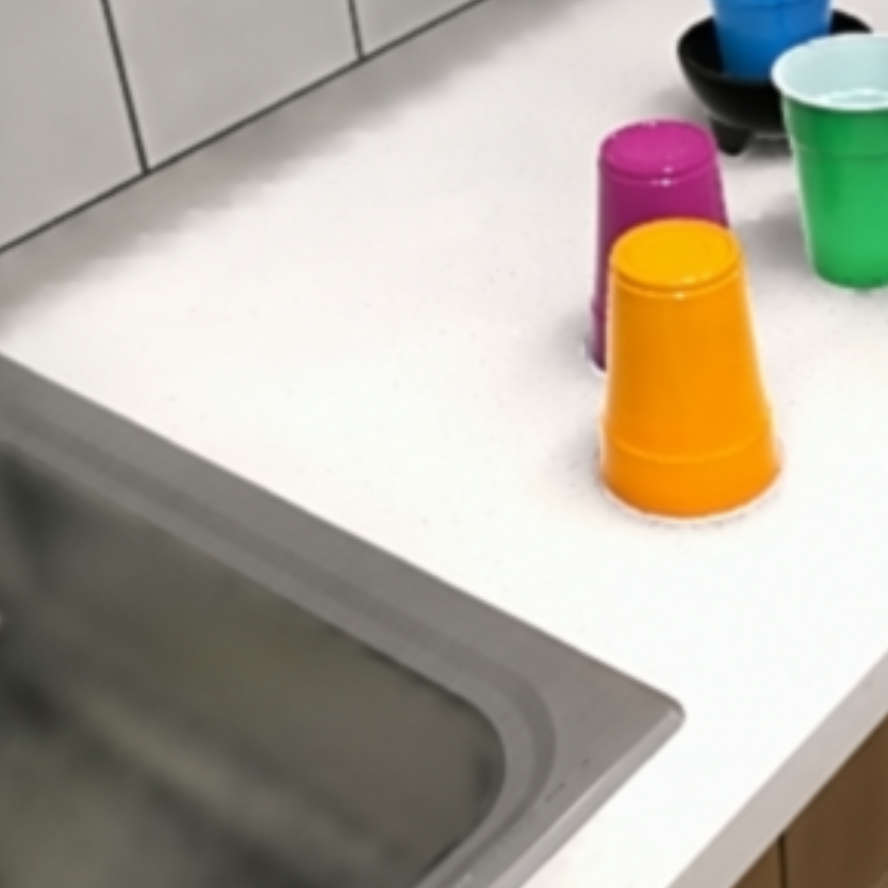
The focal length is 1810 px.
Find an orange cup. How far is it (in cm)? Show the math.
Location: (662, 390)
Endpoints: (688, 220), (688, 525)
Span in the image = 525 - 220 = 305 px
Physical span ≈ 13.9 cm
Depth = focal length · physical span / span in the image = 1810 · 13.9 / 305 = 82.5 cm
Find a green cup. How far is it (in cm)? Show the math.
Location: (849, 124)
Endpoints: (861, 34), (861, 287)
Span in the image = 287 - 34 = 253 px
Physical span ≈ 13.7 cm
Depth = focal length · physical span / span in the image = 1810 · 13.7 / 253 = 98.0 cm
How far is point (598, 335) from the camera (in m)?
0.93
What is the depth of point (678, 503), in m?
0.82
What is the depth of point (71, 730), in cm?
92.9
